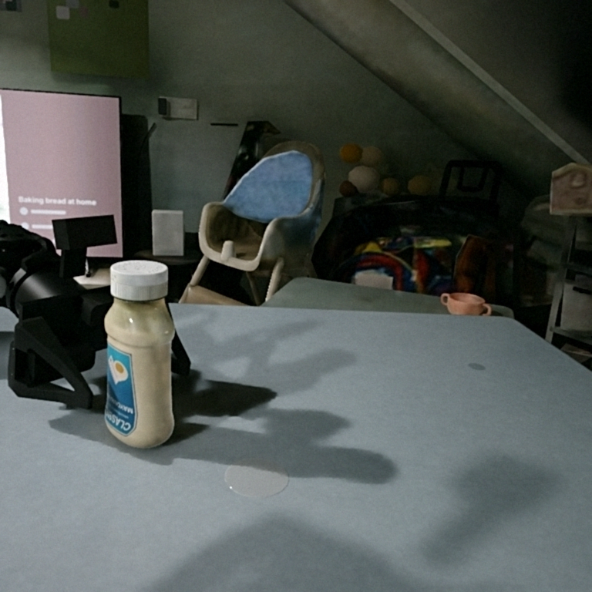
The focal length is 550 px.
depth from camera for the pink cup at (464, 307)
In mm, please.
1612
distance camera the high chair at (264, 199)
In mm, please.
1991
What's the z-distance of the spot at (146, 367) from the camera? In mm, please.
402
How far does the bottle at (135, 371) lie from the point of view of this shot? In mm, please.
402
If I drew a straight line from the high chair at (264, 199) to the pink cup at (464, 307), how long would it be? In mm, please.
810
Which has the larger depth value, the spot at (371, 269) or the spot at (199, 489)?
spot at (371, 269)
